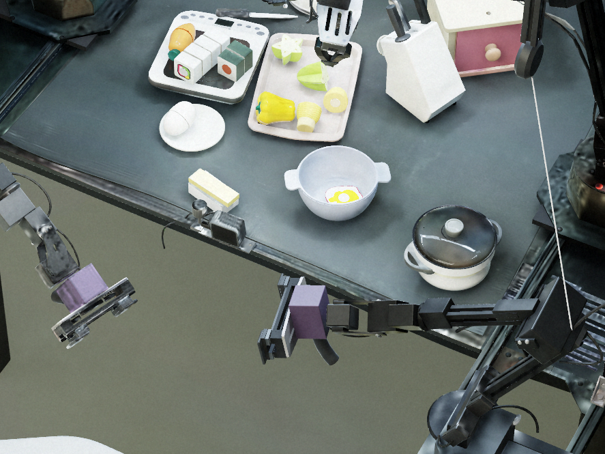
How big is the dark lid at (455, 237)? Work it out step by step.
Physical size: about 12.1 cm
Edge pixels: (412, 237), (497, 237)
Size in the image = 497 - 412 = 85 px
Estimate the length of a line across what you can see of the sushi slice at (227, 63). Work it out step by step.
Physical size: about 4.7 cm
Edge pixels: (217, 58), (244, 72)
Size in the image = sqrt((244 - 217)^2 + (72 - 58)^2) = 30 px
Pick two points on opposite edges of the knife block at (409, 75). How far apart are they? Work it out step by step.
Physical size: about 11.5 cm
Edge pixels: (386, 85), (452, 58)
Size in the image = sqrt((452 - 386)^2 + (85 - 58)^2) = 71 px
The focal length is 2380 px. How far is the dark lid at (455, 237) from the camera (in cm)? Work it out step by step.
Distance = focal length * physical size / size in the image = 2380 * 12.1 / 85 = 338.8 cm
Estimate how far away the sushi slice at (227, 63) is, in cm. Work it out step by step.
Distance = focal length * physical size / size in the image = 2380 * 4.7 / 30 = 372.9 cm
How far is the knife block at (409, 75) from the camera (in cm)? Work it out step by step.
Distance = focal length * physical size / size in the image = 2380 * 11.5 / 71 = 385.5 cm
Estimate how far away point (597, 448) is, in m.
3.530
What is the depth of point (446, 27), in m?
3.637
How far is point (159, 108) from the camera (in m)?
3.675
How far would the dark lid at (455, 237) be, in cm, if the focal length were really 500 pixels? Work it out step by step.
Distance = focal length * physical size / size in the image = 500 * 12.1 / 85 = 71.2 cm
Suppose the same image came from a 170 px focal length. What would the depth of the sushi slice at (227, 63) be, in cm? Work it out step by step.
Distance = focal length * physical size / size in the image = 170 * 4.7 / 30 = 26.6 cm
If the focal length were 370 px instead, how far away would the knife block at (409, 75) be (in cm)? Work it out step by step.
Distance = focal length * physical size / size in the image = 370 * 11.5 / 71 = 59.9 cm
